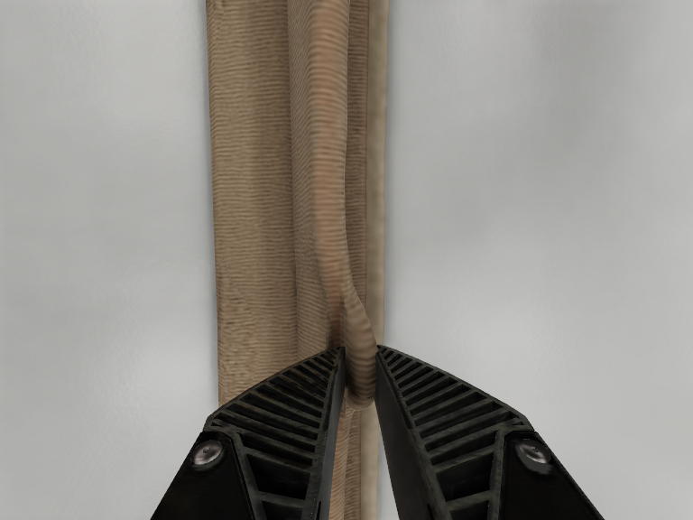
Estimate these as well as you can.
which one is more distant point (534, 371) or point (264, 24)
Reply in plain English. Point (534, 371) is deeper.
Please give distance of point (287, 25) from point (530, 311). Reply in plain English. Approximately 199 millimeters.
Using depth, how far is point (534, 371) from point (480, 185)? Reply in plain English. Estimated: 120 millimeters.
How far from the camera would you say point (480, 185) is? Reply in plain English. It's roughly 161 millimeters from the lens.
